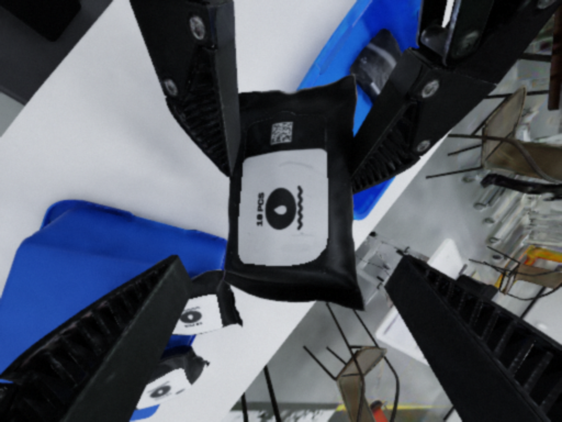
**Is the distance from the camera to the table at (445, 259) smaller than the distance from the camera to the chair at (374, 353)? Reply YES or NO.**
YES

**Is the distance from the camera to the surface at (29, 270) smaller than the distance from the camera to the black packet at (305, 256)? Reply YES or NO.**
NO

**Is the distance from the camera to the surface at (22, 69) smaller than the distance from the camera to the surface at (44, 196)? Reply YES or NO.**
NO

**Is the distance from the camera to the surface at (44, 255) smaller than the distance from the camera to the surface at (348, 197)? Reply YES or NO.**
NO

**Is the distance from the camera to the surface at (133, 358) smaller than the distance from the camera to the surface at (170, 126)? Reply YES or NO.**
YES

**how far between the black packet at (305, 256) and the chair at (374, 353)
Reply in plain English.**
My estimate is 199.4 cm.

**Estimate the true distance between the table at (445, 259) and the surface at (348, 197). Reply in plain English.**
Straight line: 107.7 cm.

